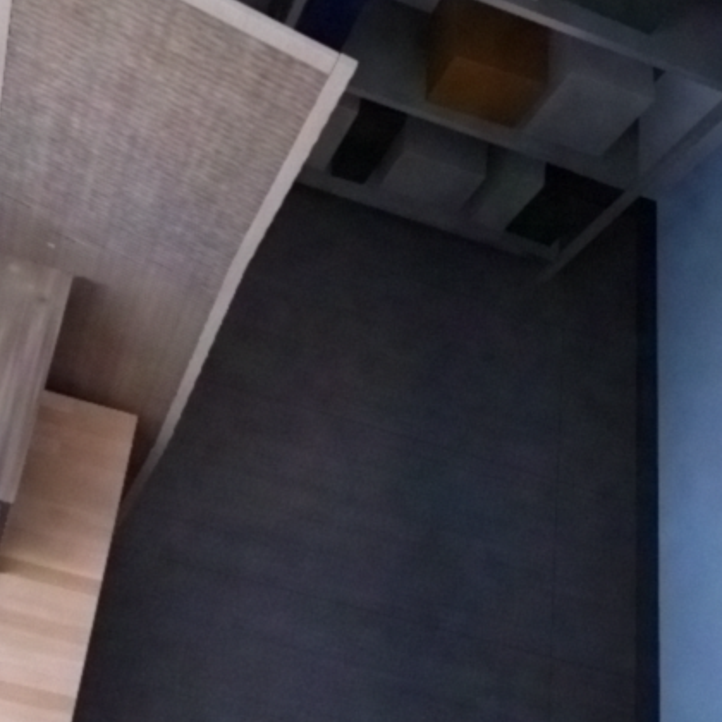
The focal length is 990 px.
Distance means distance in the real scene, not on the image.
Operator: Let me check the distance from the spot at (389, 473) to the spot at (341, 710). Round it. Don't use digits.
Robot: seventy-seven centimetres
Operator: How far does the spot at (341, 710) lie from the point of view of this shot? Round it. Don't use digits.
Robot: two hundred seventy-two centimetres
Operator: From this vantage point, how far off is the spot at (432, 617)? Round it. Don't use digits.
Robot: two hundred ninety-seven centimetres
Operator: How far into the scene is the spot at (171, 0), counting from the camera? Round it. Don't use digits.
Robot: one hundred twenty-one centimetres
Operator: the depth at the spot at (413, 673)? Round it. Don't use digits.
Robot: two hundred eighty-six centimetres
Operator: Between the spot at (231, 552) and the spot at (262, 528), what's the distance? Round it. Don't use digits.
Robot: thirteen centimetres
